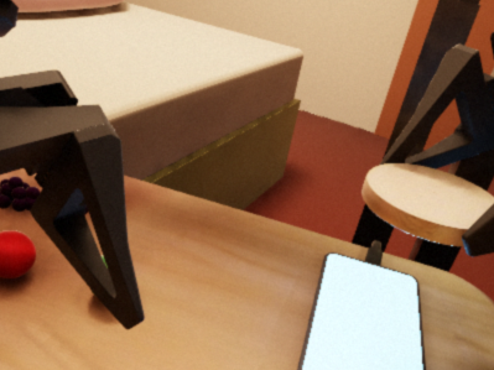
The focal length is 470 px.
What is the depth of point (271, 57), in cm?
160.8
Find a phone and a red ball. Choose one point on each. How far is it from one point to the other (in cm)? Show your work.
Phone: at (355, 360), depth ≈ 27.6 cm
Red ball: at (8, 246), depth ≈ 28.3 cm
Gap in the image plane ≈ 21.9 cm
Depth gap = 28.3 − 27.6 = 0.7 cm
Distance = √(gap in the image plane² + depth gap²) = √(21.9² + 0.7²) = 21.9 cm
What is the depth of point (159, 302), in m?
0.304
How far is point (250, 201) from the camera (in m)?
1.858
